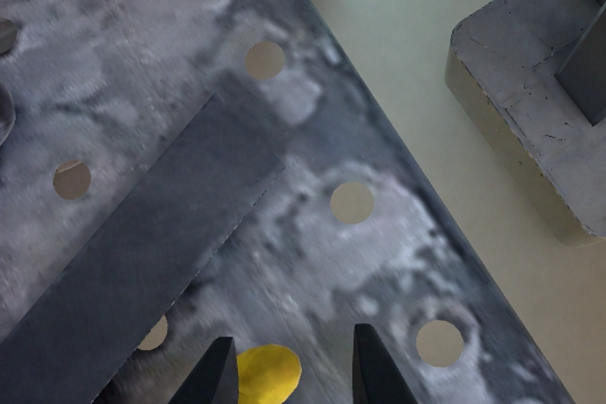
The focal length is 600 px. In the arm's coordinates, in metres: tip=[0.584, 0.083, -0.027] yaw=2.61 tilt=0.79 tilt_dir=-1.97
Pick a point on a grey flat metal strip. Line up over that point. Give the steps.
Grey flat metal strip: pixel (106, 283)
Going straight down, the gripper lands at: (327, 338)
Gap right in the picture ~ -0.060 m
Gap up in the picture ~ 0.015 m
Picture right, in the arm's axes = (cos(yaw), sin(yaw)) = (cos(2.61), sin(2.61)) = (-0.862, 0.507)
Picture up, in the arm's axes = (-sin(yaw), cos(yaw)) = (-0.507, -0.862)
Move = gap right * picture right + gap up * picture up = -0.060 * (-0.862, 0.507) + 0.015 * (-0.507, -0.862) = (0.044, -0.043) m
New position = tip + move = (0.584, 0.083) + (0.044, -0.043) = (0.628, 0.040) m
Length of the move = sqrt(0.044**2 + (-0.043)**2) = 0.062 m
Lined up to begin with (within 0.02 m)? 0.062 >= 0.02, so no
